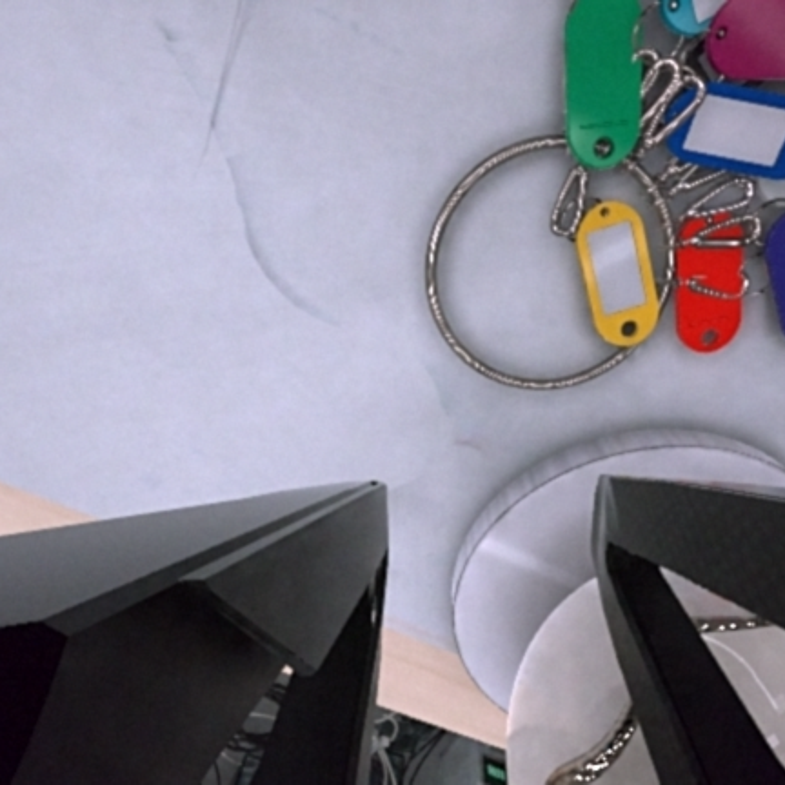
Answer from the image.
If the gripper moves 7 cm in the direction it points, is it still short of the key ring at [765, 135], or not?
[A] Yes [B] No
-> A
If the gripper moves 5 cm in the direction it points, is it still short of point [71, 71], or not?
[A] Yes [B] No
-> A
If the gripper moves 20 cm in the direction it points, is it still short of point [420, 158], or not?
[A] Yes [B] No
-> B
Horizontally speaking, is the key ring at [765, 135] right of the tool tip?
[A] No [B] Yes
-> B
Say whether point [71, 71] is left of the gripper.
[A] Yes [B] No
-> A
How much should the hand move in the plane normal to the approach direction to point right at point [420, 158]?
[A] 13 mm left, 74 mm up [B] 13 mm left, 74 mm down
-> A
